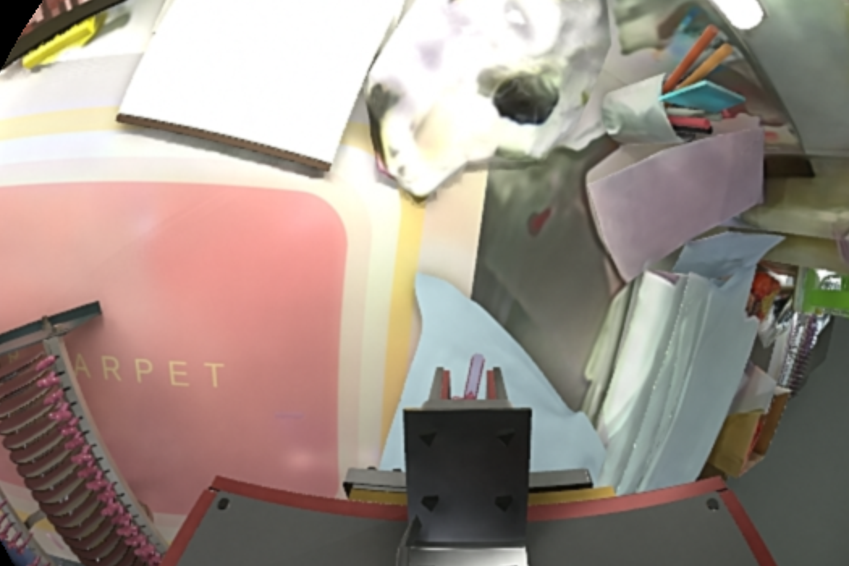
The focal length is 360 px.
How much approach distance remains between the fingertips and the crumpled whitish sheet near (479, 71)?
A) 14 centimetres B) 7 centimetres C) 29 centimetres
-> A
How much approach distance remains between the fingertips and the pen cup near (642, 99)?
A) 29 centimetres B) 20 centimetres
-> B
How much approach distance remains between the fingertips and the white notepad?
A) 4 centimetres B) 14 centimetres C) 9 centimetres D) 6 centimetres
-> C
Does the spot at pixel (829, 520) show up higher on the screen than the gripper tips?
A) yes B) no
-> B
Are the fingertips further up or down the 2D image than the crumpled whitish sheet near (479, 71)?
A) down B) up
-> A
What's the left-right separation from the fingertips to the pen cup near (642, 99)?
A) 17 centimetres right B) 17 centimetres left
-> A
